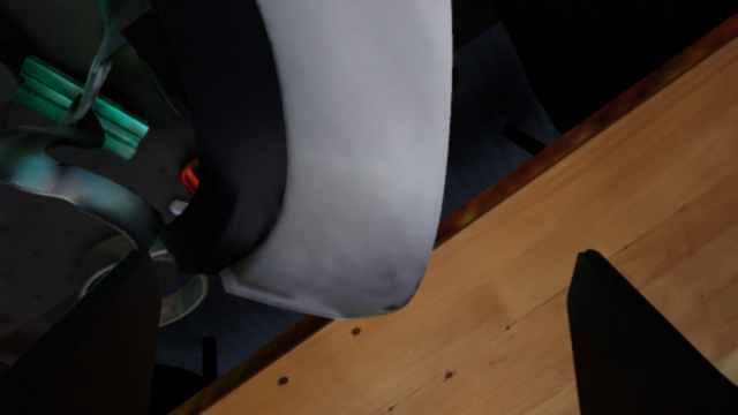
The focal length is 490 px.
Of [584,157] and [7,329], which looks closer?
[7,329]

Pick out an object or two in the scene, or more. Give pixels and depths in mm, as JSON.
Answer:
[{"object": "white headset", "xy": [347, 128], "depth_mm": 128}]

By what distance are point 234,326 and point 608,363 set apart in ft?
4.916

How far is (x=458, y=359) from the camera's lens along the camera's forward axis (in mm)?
505

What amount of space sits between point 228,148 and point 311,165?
2.5 cm

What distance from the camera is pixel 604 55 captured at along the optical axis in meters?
0.956

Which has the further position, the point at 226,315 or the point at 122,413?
the point at 226,315

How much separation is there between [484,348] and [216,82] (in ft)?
1.467

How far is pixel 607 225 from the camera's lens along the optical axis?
478 millimetres

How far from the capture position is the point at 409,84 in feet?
0.387

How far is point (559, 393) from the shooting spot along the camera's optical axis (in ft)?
1.930

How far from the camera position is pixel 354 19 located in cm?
11.7

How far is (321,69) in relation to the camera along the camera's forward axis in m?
0.126

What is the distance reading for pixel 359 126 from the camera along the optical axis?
0.416ft

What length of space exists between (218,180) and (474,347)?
1.355 feet

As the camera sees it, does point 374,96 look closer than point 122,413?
No

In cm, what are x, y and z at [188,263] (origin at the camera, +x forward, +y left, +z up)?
(18.9, 6.9, -2.1)

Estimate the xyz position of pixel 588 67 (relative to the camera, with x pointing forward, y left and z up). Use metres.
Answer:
(1.042, -0.465, 0.297)
